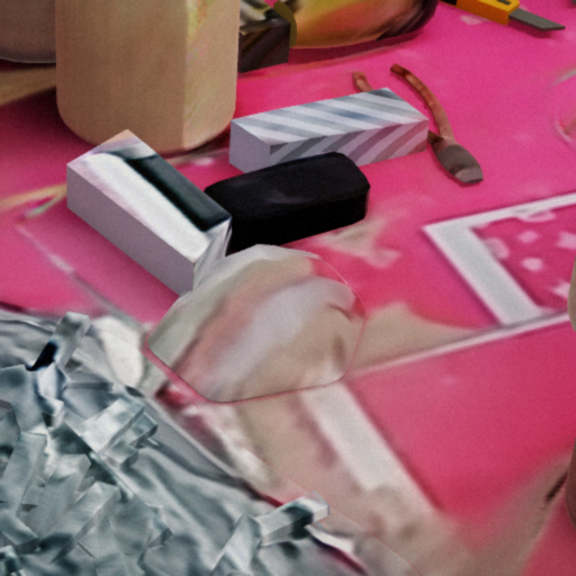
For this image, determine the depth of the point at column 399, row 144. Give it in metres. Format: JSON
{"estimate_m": 1.35}
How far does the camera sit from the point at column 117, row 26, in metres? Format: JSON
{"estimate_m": 1.27}
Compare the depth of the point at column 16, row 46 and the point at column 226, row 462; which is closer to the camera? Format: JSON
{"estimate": "point at column 226, row 462"}
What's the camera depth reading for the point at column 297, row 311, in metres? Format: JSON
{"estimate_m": 1.17}
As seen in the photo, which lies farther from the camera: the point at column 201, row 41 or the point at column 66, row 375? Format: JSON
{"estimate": "point at column 201, row 41"}
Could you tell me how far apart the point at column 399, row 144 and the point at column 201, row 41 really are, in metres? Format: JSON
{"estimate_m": 0.16}
